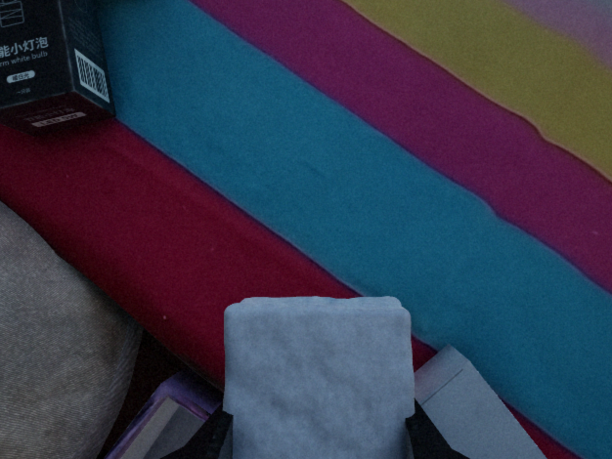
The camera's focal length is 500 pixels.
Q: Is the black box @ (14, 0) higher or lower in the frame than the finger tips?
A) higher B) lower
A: A) higher
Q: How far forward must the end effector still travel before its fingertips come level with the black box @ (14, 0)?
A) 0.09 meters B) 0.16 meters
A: A) 0.09 meters
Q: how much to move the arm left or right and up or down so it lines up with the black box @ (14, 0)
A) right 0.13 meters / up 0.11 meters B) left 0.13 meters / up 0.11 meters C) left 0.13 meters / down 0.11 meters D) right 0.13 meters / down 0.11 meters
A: B) left 0.13 meters / up 0.11 meters
